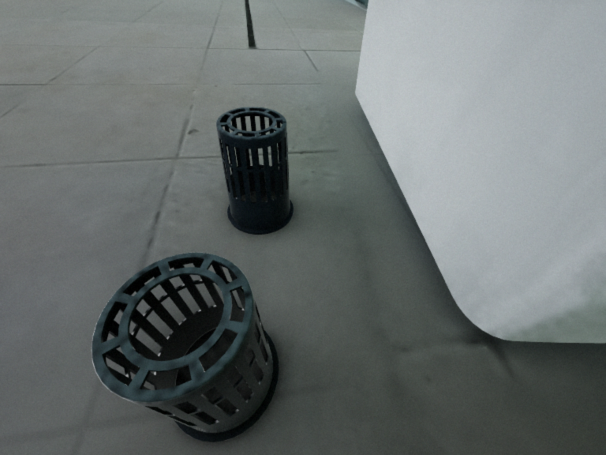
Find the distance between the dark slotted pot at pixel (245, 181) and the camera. 9.0 inches
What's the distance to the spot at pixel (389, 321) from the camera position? 8.5 inches
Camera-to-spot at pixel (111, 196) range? 11.9 inches
